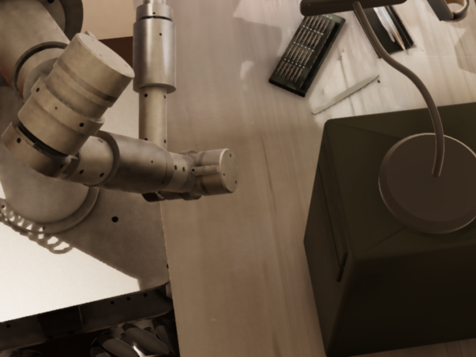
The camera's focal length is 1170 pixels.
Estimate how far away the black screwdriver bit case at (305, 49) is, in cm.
186.0
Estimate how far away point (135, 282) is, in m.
2.122
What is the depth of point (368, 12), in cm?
188.8
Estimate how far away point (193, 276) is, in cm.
164.7
